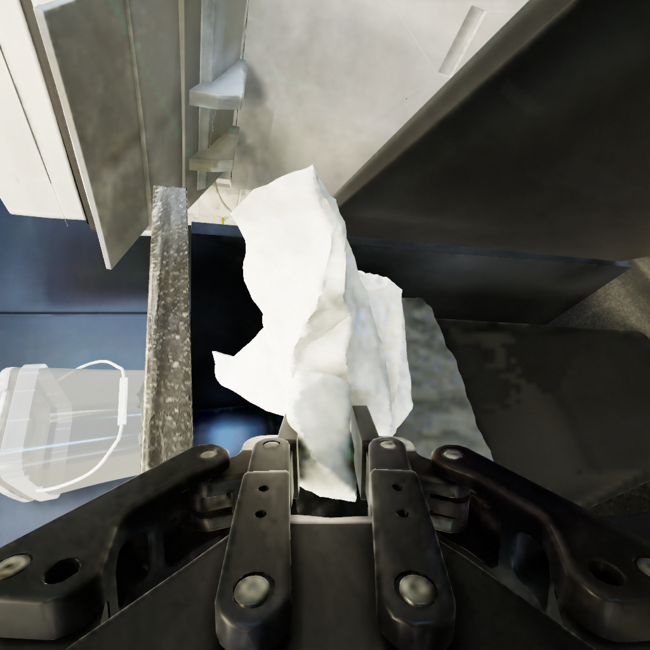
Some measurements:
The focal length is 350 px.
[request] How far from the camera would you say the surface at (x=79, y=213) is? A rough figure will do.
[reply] Approximately 29 inches.
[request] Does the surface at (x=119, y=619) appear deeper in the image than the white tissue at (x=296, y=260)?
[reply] Nope.
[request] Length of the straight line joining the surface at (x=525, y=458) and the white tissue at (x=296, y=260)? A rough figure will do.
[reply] Approximately 17 inches.
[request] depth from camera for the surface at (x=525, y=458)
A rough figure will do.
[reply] Approximately 17 inches.
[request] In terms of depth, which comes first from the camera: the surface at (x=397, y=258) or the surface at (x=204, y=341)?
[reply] The surface at (x=397, y=258).
